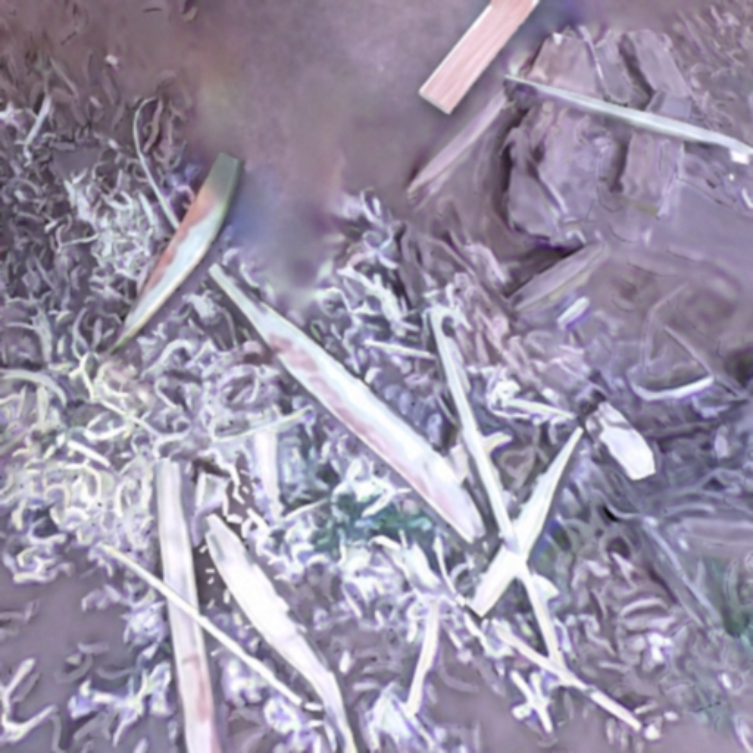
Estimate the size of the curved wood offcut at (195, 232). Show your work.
Physical size ~ 14.3 cm
Endpoints: (138, 332), (237, 160)
Size in pixels = sqrt((237 - 138)**2 + (332 - 160)**2) = 198 px
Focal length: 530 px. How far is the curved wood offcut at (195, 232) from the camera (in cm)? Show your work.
Distance from the camera = focal length * physical size / size in pixels = 530 * 14.3 / 198 = 38.3 cm
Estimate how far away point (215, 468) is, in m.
0.367
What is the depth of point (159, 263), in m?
0.375
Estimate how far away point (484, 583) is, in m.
0.359
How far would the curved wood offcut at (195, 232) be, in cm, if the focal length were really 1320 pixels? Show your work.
Distance from the camera = focal length * physical size / size in pixels = 1320 * 14.3 / 198 = 95.3 cm
